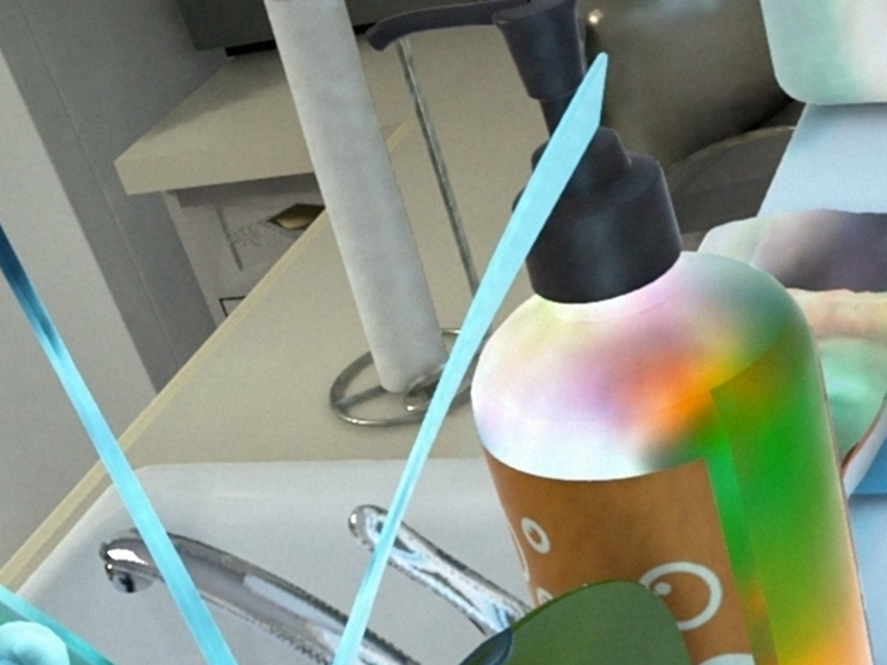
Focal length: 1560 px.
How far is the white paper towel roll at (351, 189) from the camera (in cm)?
105.4
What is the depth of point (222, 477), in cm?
105.4
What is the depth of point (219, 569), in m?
0.705
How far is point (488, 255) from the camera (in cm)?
125.8
